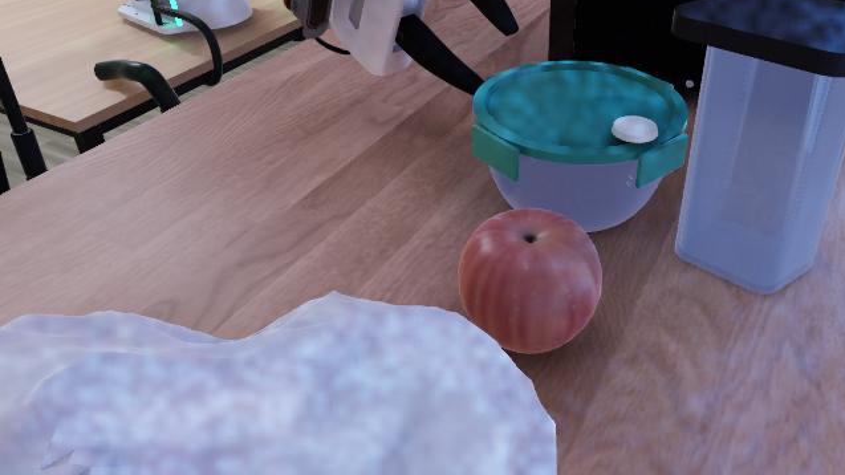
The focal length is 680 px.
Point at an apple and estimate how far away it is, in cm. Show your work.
Position in the image: (516, 260)
Edge pixels: (529, 208), (529, 354)
Apparent size = 354 - 208 = 146 px
True size ≈ 7.4 cm
Depth = focal length · true size / apparent size = 680 · 7.4 / 146 = 34.5 cm
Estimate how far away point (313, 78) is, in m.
0.675
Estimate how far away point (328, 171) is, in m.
0.525
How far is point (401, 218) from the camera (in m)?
0.473
